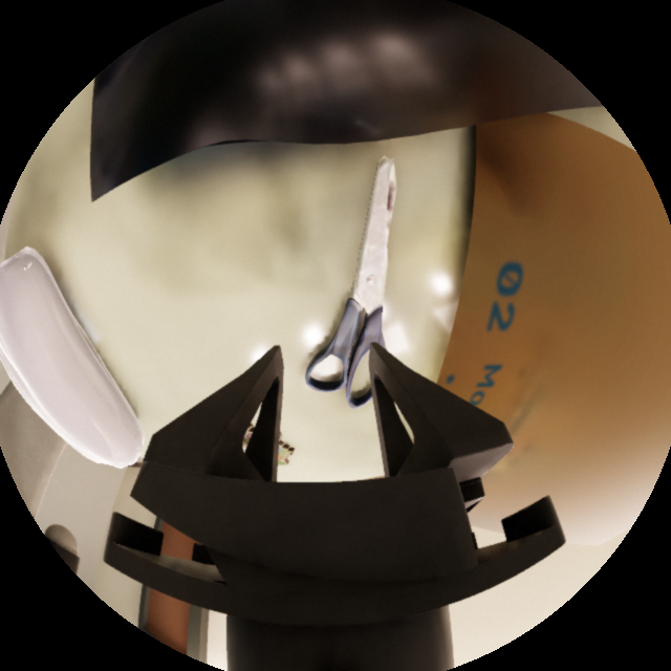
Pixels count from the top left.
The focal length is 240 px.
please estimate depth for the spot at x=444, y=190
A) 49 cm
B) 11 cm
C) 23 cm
B
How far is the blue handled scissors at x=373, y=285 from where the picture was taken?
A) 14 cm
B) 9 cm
A
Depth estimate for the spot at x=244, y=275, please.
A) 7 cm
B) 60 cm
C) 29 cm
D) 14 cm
D
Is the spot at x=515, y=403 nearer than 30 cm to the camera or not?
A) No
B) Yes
B
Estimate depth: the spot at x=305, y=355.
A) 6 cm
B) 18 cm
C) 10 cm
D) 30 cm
B
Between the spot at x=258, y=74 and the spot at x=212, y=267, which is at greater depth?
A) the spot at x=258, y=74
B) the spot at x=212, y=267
B
